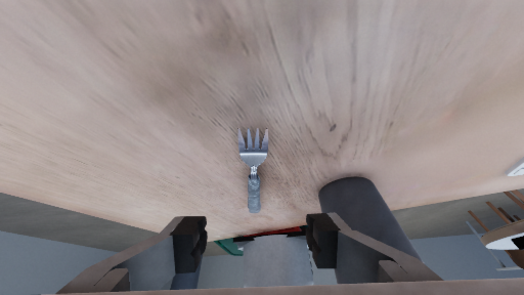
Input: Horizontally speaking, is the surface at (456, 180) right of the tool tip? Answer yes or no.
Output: Yes.
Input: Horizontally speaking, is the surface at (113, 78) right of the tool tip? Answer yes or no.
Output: No.
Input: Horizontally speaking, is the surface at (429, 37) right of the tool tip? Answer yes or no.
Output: Yes.
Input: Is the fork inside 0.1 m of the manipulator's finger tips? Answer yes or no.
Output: Yes.
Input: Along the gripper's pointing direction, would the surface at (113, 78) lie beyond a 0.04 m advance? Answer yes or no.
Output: No.
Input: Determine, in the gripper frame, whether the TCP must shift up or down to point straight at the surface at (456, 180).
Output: Down.
